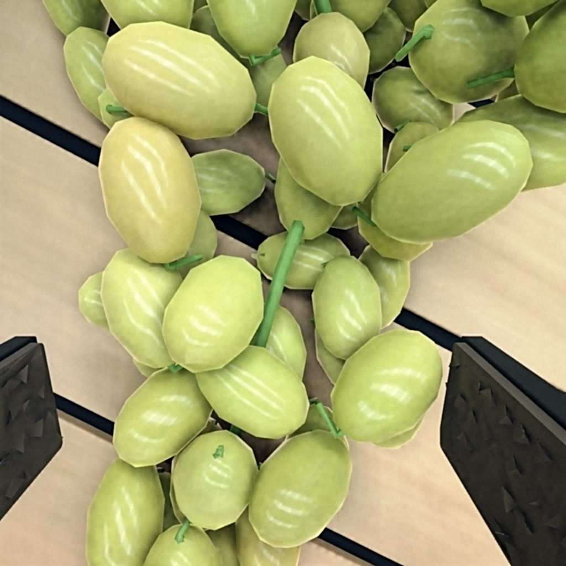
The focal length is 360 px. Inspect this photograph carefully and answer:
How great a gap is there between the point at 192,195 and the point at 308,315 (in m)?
0.059

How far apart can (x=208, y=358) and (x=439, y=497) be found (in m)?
0.101

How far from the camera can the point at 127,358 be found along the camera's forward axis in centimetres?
11.1

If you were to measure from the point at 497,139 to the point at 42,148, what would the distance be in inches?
4.78

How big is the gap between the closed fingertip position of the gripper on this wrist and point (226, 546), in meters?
0.049

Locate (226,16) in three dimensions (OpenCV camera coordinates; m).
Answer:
(-0.010, -0.048, 0.065)

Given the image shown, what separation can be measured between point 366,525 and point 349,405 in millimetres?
73

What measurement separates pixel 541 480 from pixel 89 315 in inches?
3.56

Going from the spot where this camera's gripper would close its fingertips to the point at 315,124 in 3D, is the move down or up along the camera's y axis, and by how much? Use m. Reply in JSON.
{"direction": "up", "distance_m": 0.047}

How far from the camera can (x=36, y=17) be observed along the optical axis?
0.360 feet

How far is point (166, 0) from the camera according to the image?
0.202 ft

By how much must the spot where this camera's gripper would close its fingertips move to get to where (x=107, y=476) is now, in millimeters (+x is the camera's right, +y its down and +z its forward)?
(-34, 22, 10)

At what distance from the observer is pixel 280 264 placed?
0.086m

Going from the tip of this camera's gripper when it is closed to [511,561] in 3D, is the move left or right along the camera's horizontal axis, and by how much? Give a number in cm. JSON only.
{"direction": "right", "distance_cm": 4.0}

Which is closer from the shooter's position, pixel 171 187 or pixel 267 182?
pixel 171 187

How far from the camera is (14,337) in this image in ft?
0.232

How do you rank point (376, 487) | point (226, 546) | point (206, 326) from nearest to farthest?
point (206, 326), point (226, 546), point (376, 487)

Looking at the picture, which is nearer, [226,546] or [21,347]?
[21,347]

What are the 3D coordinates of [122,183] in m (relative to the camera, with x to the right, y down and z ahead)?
(-0.027, -0.017, 0.061)

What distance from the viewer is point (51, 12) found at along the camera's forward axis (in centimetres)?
9.7

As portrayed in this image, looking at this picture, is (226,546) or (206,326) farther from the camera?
(226,546)

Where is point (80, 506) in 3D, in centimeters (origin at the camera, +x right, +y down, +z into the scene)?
(-6.3, 6.9, 11.1)

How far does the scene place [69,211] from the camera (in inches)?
4.34

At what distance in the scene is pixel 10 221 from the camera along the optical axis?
0.110 metres

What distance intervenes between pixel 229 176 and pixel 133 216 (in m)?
0.037

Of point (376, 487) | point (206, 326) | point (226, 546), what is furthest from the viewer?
point (376, 487)

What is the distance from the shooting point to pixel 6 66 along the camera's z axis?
10.9 centimetres
